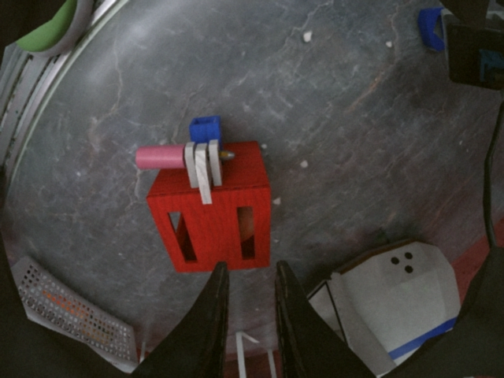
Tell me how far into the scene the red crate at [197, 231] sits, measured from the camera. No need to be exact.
0.15 metres
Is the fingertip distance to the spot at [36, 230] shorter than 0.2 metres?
No
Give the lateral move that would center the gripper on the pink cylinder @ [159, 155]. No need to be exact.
Left 0.05 metres
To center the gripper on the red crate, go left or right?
Left
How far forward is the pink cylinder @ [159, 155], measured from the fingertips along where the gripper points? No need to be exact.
0.05 metres
